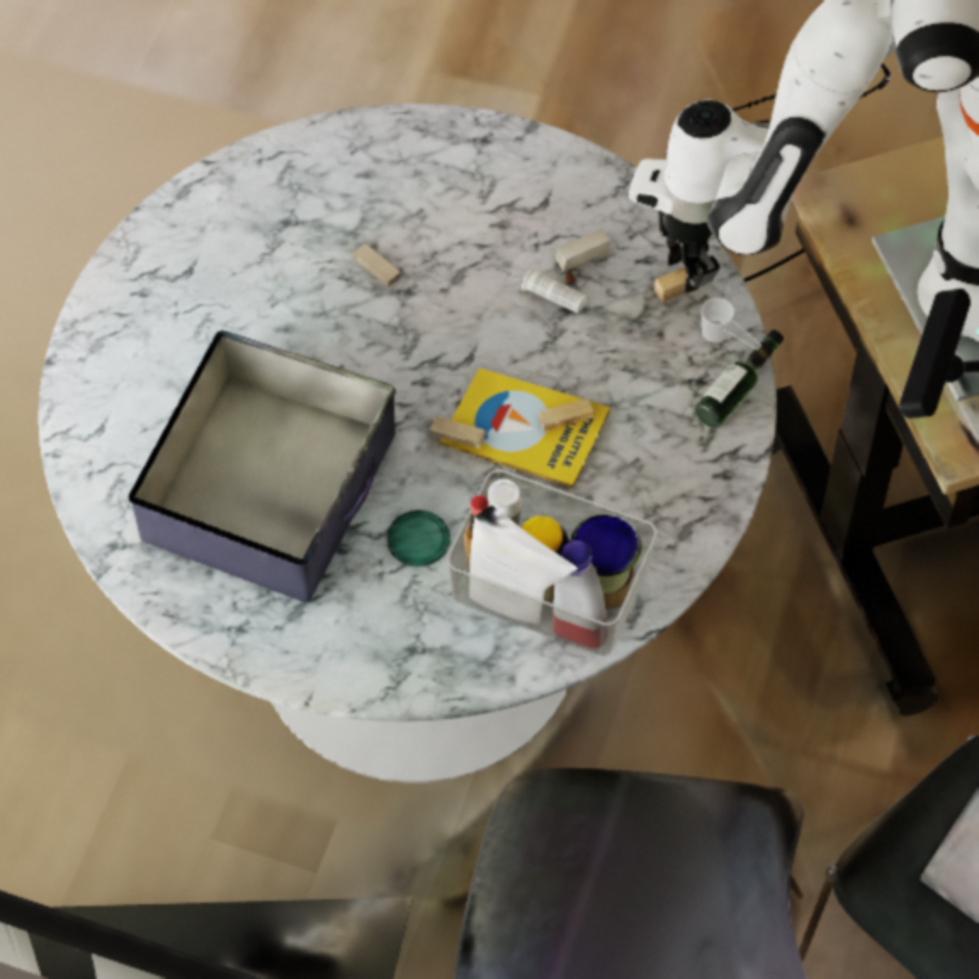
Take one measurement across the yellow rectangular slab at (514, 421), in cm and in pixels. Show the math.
Physical span: about 19.7 cm
Opposite edges: (460, 404), (591, 447)
Span in pixels = sqrt((591 - 460)^2 + (447 - 404)^2) = 138 px
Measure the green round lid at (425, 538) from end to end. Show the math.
Physical span: about 8.8 cm
Opposite edges: (386, 538), (450, 538)
Span in pixels = 450 - 386 = 64 px
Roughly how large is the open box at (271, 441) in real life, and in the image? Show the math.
Physical span: about 32.5 cm
Opposite edges: (214, 569), (310, 358)
Span in pixels = sqrt((310 - 214)^2 + (569 - 358)^2) = 232 px
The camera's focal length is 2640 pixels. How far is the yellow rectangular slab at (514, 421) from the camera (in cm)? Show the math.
Depth = focal length * physical span / span in pixels = 2640 * 19.7 / 138 = 376.9 cm
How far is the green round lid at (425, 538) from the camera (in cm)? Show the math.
Depth = focal length * physical span / span in pixels = 2640 * 8.8 / 64 = 363.0 cm
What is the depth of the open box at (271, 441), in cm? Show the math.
Depth = focal length * physical span / span in pixels = 2640 * 32.5 / 232 = 369.8 cm
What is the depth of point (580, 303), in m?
3.80
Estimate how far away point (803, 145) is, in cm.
335.1
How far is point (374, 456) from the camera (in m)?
3.66
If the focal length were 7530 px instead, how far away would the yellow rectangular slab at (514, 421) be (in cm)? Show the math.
Depth = focal length * physical span / span in pixels = 7530 * 19.7 / 138 = 1074.9 cm
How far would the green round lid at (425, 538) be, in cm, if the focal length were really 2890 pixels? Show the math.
Depth = focal length * physical span / span in pixels = 2890 * 8.8 / 64 = 397.4 cm
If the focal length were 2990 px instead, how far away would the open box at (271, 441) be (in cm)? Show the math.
Depth = focal length * physical span / span in pixels = 2990 * 32.5 / 232 = 418.9 cm
